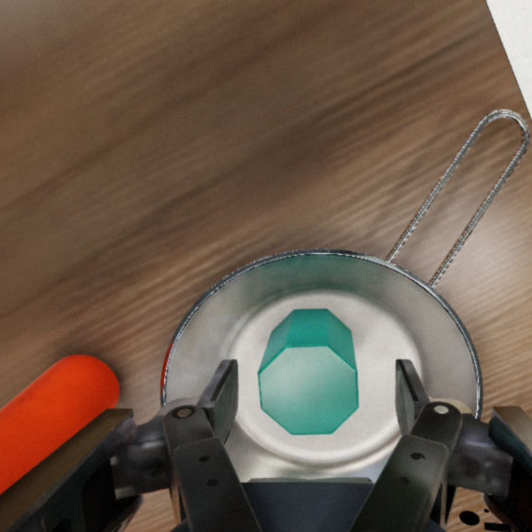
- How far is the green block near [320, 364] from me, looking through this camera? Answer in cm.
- 15.3 cm
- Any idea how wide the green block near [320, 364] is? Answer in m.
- 0.037 m
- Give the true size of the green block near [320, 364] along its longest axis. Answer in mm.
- 52 mm
